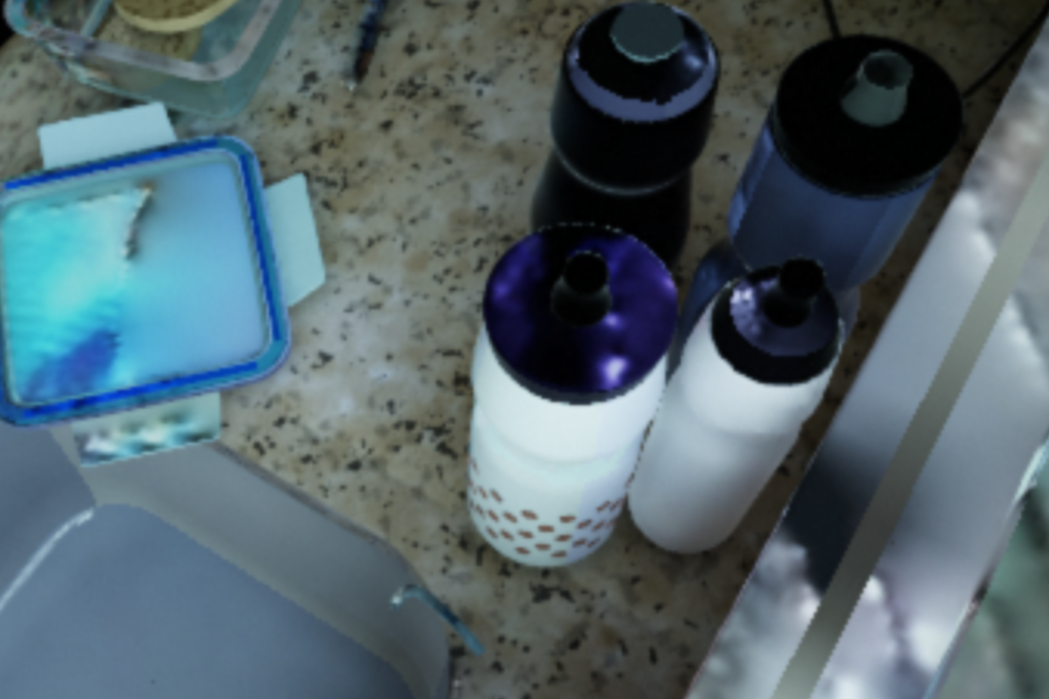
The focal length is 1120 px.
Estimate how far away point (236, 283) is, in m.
0.672
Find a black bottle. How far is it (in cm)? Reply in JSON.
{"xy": [660, 159], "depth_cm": 48.6}
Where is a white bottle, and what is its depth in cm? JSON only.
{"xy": [700, 434], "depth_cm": 47.4}
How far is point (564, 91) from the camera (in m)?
0.483
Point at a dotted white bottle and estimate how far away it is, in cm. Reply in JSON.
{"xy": [583, 477], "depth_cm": 49.0}
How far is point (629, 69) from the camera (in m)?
0.466
